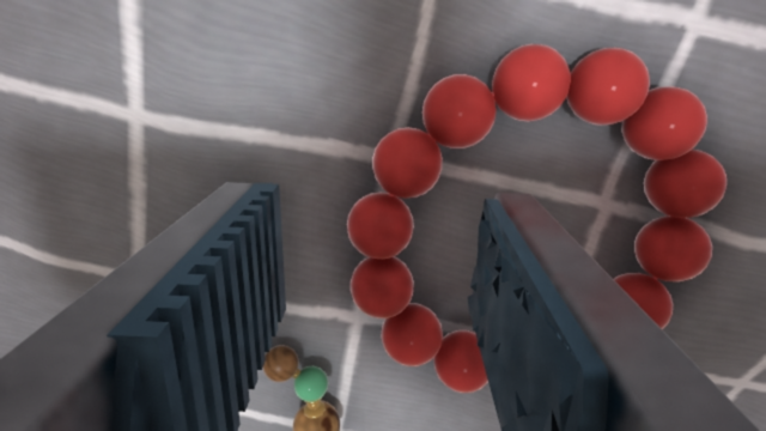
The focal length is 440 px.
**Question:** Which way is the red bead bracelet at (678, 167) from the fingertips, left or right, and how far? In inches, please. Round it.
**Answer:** 2 to the right

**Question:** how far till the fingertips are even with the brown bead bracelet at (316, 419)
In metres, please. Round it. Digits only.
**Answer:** 0.01

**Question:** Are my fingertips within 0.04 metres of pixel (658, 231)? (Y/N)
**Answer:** N

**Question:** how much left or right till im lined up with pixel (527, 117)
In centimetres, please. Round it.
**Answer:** 3 to the right

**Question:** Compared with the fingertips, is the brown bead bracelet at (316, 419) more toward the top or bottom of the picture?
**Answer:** bottom

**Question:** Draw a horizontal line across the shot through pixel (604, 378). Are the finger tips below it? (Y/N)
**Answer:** N

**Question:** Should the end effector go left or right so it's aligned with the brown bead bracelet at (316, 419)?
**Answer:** left

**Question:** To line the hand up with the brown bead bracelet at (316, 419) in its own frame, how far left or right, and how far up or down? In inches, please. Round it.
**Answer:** 1 to the left / 2 down

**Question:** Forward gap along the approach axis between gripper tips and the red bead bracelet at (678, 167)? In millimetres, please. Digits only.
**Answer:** 13

